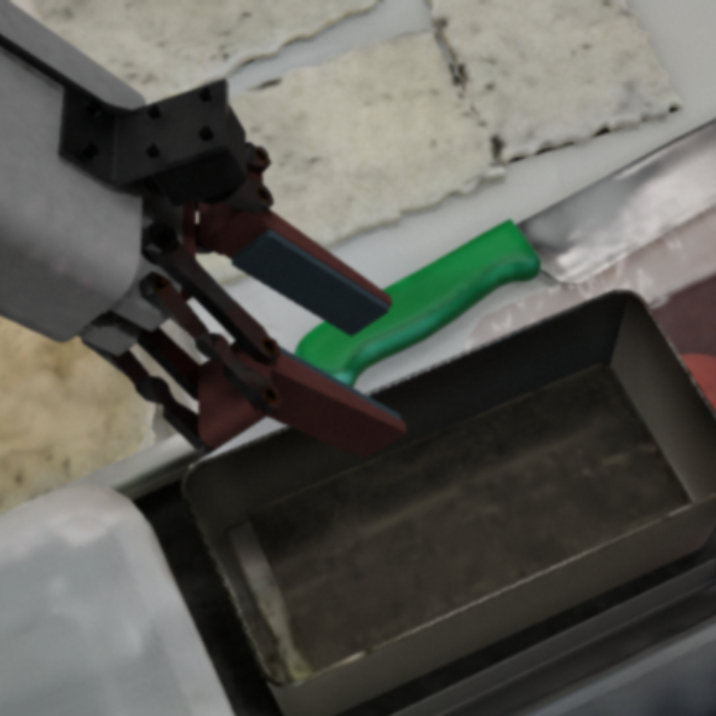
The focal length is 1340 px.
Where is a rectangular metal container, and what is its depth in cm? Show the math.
Position in the image: (252, 473)
Edges: (230, 605), (704, 394)
Size in pixels = sqrt((704 - 230)**2 + (605 - 394)**2) = 519 px
Physical size ~ 23.6 cm
Depth = focal length * physical size / size in pixels = 1340 * 23.6 / 519 = 60.9 cm
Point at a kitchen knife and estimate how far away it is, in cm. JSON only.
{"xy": [632, 217], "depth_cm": 69.1}
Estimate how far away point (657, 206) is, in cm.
69.4
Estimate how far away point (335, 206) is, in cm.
69.9
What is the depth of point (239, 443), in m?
0.651
